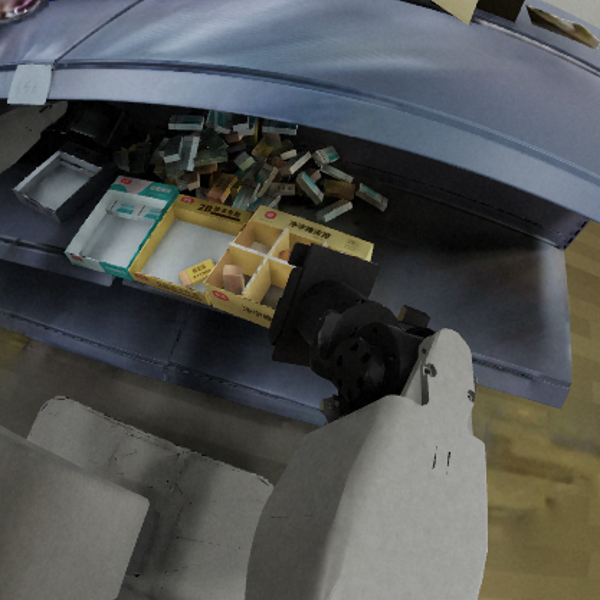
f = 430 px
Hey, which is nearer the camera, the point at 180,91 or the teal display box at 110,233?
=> The point at 180,91
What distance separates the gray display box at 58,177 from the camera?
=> 70.1 centimeters
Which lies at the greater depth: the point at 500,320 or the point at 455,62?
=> The point at 500,320
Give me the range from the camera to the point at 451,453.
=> 18.4 centimeters
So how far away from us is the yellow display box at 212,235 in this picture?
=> 64.2 centimeters
